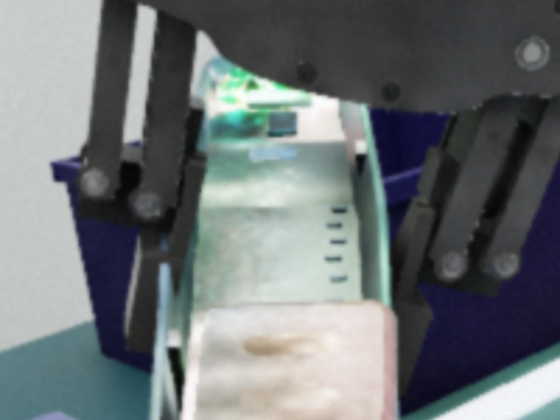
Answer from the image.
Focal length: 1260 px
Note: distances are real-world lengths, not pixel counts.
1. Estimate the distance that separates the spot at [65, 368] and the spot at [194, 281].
Best guess: 70.7 cm.
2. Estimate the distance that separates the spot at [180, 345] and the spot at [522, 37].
Best guess: 7.9 cm.
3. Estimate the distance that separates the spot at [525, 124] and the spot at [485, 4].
Best guess: 3.6 cm.
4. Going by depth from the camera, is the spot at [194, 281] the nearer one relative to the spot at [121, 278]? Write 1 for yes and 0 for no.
1
